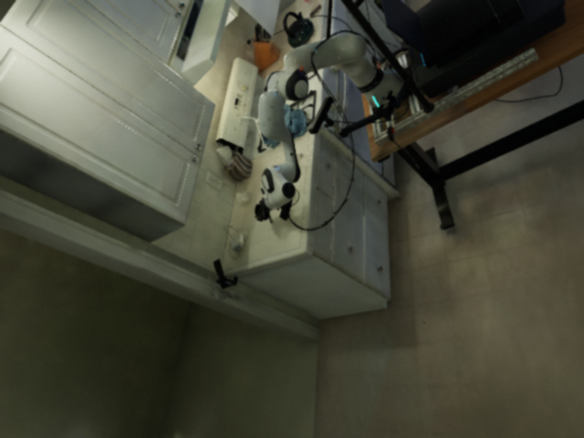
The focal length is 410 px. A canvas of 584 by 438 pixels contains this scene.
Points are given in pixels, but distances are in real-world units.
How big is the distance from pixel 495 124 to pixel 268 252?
5.545ft

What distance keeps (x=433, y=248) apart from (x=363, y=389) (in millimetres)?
938

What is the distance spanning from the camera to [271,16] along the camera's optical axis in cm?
282.3

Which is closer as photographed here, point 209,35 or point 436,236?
point 209,35

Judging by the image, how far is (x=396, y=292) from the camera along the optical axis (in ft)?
8.380

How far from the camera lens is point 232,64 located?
2.924 m

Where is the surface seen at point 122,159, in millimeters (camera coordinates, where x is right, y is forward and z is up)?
(-689, 1674, 243)

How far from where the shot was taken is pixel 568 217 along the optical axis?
2.088 metres

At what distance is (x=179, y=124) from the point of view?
196.3 cm

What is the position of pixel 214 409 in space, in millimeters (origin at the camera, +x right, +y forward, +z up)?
(-593, 3159, -1462)

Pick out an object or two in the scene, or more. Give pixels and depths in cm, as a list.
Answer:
- black clamp [224, 281]: 216.5 cm
- kitchen cabinet [372, 205]: 258.6 cm
- striped tissue box [242, 164]: 250.3 cm

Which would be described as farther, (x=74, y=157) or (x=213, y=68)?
(x=213, y=68)

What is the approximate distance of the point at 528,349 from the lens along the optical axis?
6.387ft

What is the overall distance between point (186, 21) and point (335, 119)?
3.189ft

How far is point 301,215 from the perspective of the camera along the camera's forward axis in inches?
80.45

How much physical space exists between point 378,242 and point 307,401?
112.6cm

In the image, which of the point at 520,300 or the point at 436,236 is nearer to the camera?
the point at 520,300

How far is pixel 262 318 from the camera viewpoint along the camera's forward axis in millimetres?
2435
